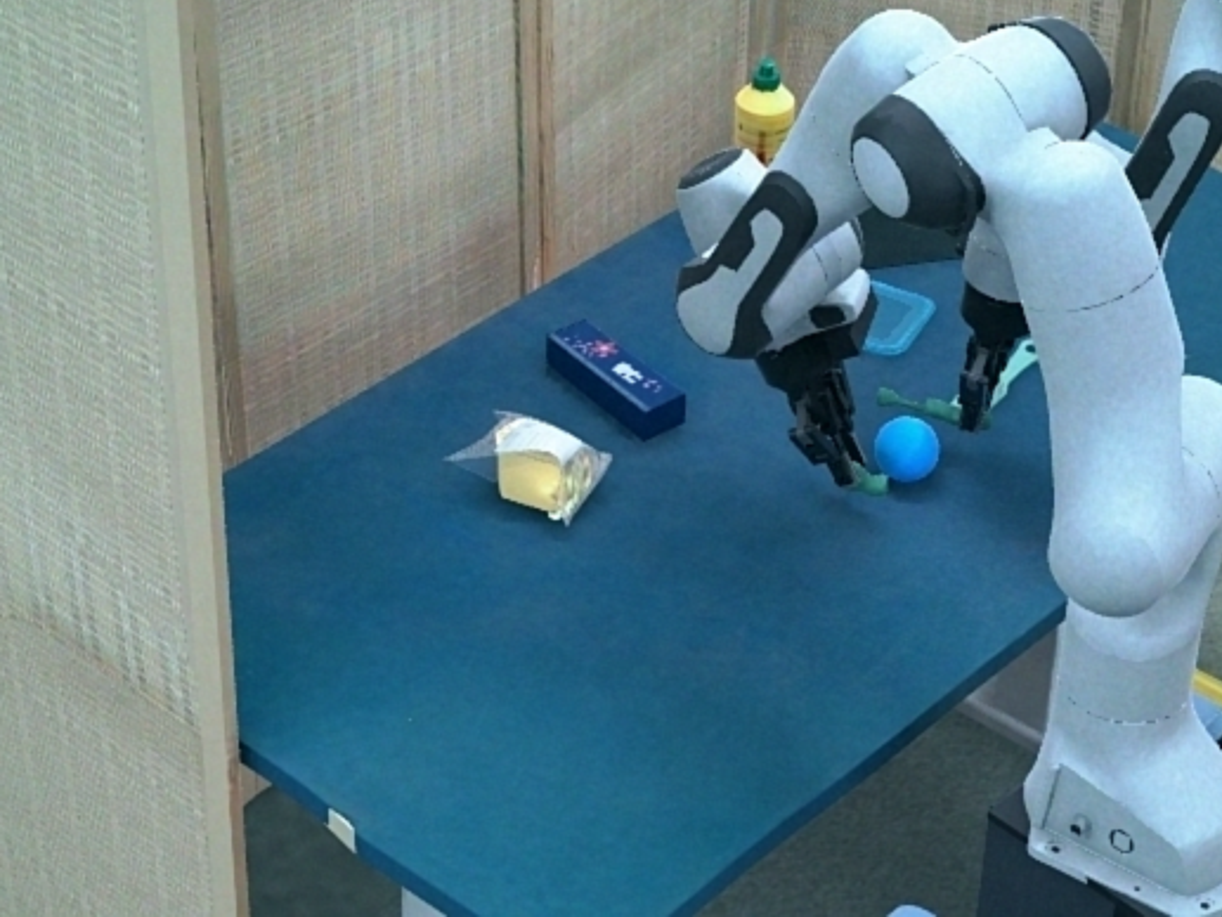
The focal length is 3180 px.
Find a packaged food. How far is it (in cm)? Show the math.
Position in the image: (547, 452)
Opposite edges: (482, 438), (590, 492)
Size in pixels = √((590 − 482)² + (492 − 438)²) = 121 px
Actual size ≈ 11.4 cm
Depth = focal length × actual size ÷ size in pixels = 3180 × 11.4 ÷ 121 = 299.6 cm
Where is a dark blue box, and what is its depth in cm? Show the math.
Position in the image: (587, 365)
Opposite edges: (596, 403), (635, 354)
Size in pixels = √((635 − 596)² + (403 − 354)²) = 63 px
Actual size ≈ 6.3 cm
Depth = focal length × actual size ÷ size in pixels = 3180 × 6.3 ÷ 63 = 318.0 cm
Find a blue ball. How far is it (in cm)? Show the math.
Position in the image: (911, 443)
Opposite edges: (906, 415), (906, 481)
Size in pixels = 481 − 415 = 66 px
Actual size ≈ 6.3 cm
Depth = focal length × actual size ÷ size in pixels = 3180 × 6.3 ÷ 66 = 303.5 cm
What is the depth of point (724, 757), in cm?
273.5
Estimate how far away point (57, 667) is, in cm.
286.6
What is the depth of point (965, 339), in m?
3.272
